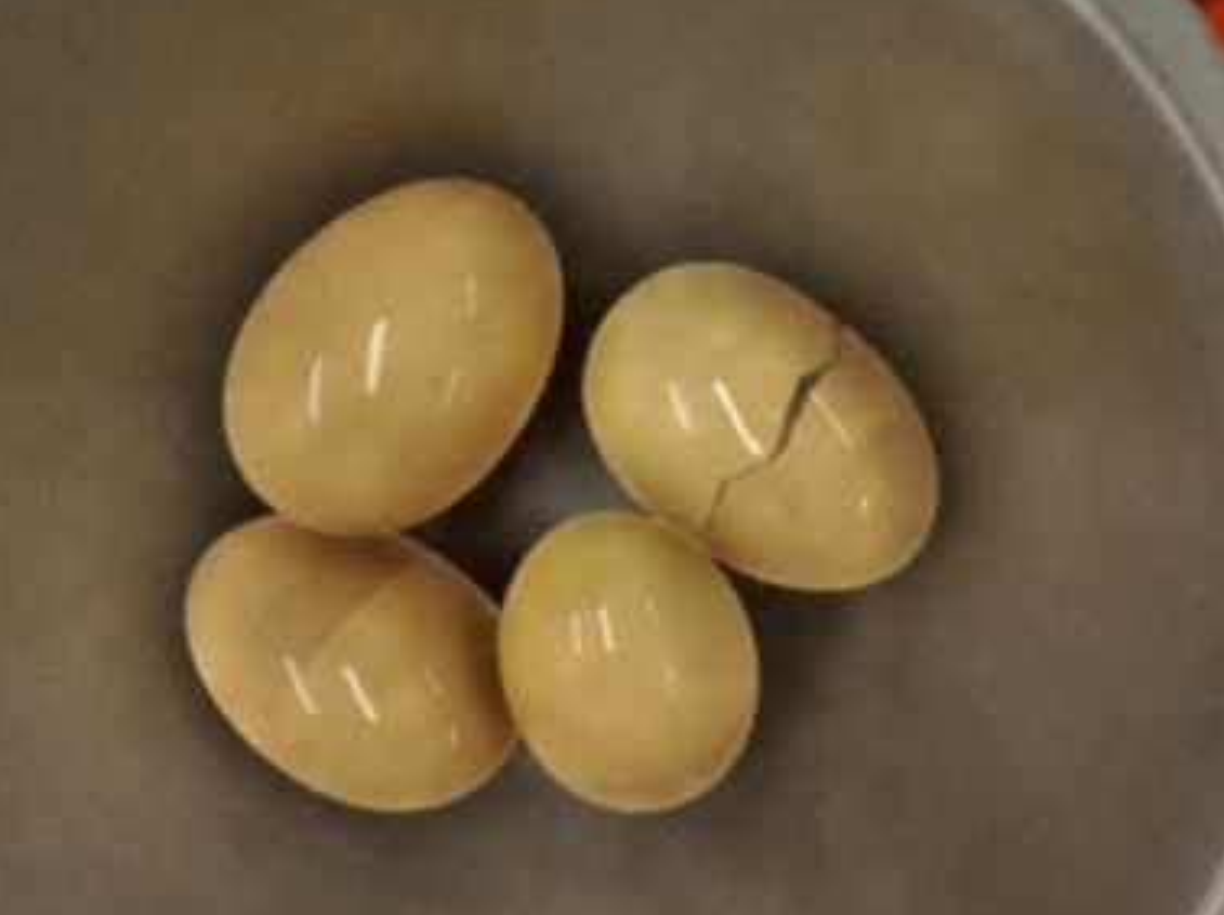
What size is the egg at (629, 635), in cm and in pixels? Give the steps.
Actual size ≈ 4.9 cm
Edges: (629, 512), (629, 810)
Size in the image = 810 - 512 = 298 px
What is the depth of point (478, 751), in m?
0.132
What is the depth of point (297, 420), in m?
0.113
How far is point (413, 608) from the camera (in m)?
0.129
